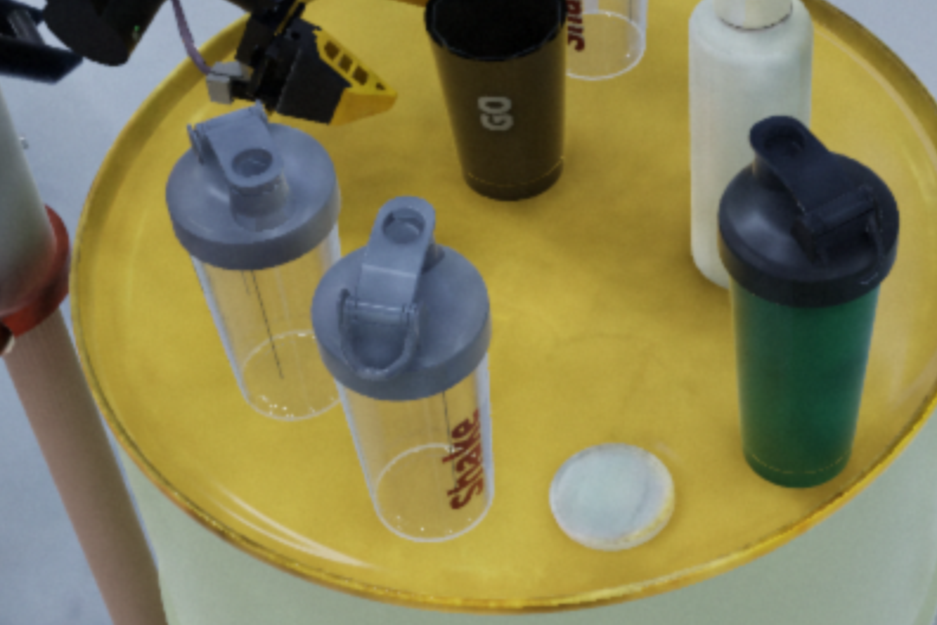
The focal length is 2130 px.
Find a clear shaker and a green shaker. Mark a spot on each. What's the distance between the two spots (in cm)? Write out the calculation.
Clear shaker: pixel (412, 448), depth ≈ 114.1 cm
Green shaker: pixel (786, 415), depth ≈ 118.0 cm
Offset across the image ≈ 20.3 cm
Depth offset = 118.0 - 114.1 = 3.9 cm
Total distance = √(offset across the image² + depth offset²) = √(20.3² + 3.9²) = 20.7 cm
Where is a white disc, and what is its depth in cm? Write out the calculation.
Position in the image: (630, 503)
Edge pixels: (549, 497), (673, 497)
Span in pixels = 673 - 549 = 124 px
True span ≈ 7.2 cm
Depth = focal length × true span / span in pixels = 2130 × 7.2 / 124 = 123.7 cm
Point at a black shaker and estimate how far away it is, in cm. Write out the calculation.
Position in the image: (512, 145)
Edge pixels: (440, 82), (564, 82)
Span in pixels = 564 - 440 = 124 px
True span ≈ 7.7 cm
Depth = focal length × true span / span in pixels = 2130 × 7.7 / 124 = 132.3 cm
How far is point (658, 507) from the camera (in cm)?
122.4
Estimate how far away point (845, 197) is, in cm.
107.2
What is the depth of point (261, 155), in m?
1.138
